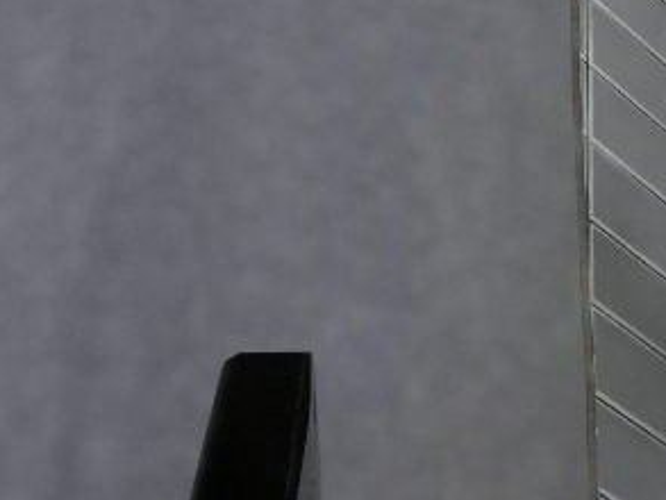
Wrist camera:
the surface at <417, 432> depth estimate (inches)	11
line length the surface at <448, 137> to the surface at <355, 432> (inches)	2
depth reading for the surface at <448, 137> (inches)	12
